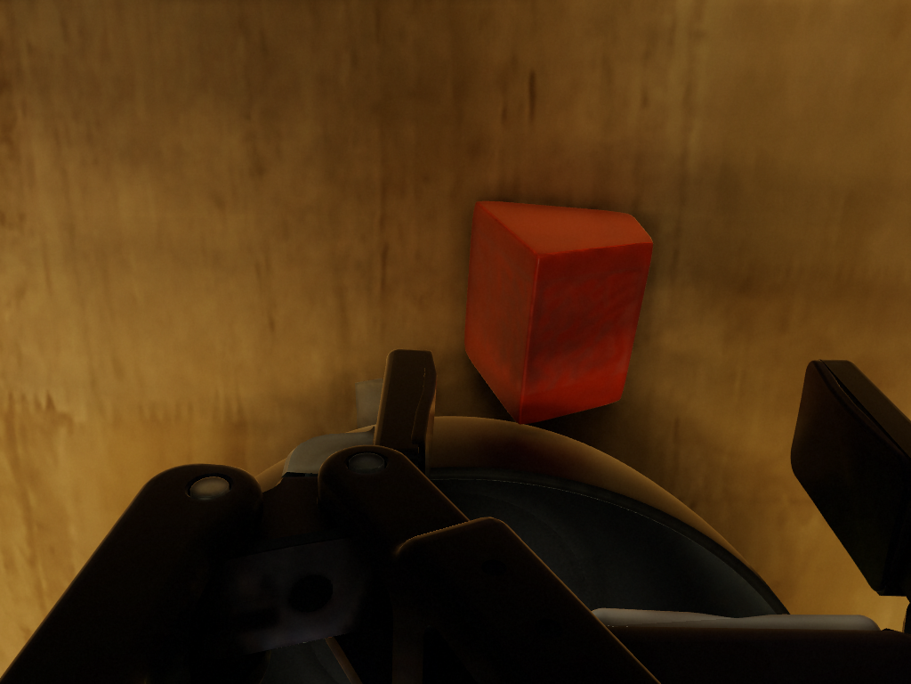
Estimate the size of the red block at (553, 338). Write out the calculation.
Physical size ≈ 5.0 cm
Opposite edges: (547, 419), (564, 206)
Size in pixels = √((564 − 547)² + (419 − 206)²) = 214 px
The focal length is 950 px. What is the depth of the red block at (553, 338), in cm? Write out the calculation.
Distance from the camera = focal length × physical size ÷ size in pixels = 950 × 5.0 ÷ 214 = 22.2 cm
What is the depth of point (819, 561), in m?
0.271
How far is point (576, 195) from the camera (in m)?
0.225
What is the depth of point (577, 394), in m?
0.213
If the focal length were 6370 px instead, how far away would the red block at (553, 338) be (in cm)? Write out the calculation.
Distance from the camera = focal length × physical size ÷ size in pixels = 6370 × 5.0 ÷ 214 = 148.8 cm
